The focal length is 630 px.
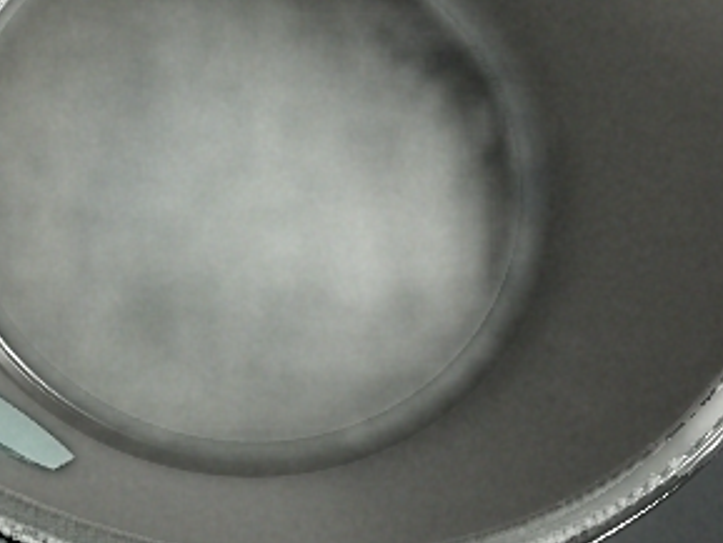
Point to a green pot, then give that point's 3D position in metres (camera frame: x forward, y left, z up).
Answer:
(544, 66), at (0.176, -0.052, 0.059)

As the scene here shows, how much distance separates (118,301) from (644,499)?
0.116m

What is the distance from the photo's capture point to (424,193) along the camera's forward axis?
17.4 cm

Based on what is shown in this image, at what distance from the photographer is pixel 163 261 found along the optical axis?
15.2cm

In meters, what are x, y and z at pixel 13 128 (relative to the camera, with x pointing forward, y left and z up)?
(0.148, 0.085, 0.035)

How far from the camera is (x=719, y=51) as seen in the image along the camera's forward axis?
0.402 feet

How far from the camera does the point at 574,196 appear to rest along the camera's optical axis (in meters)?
0.167

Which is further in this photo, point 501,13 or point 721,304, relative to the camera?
point 501,13

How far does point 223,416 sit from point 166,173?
0.200ft

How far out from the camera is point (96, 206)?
15.0 centimetres

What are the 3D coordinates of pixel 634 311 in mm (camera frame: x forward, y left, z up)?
(122, -52, -7)

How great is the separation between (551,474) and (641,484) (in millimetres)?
14

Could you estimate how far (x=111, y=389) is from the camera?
144mm

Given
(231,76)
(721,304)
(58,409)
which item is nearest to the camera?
(721,304)

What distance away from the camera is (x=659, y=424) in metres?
0.087

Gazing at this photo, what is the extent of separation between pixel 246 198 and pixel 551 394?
0.086 metres

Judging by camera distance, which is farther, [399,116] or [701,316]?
[399,116]

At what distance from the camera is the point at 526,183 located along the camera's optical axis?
18.3 centimetres
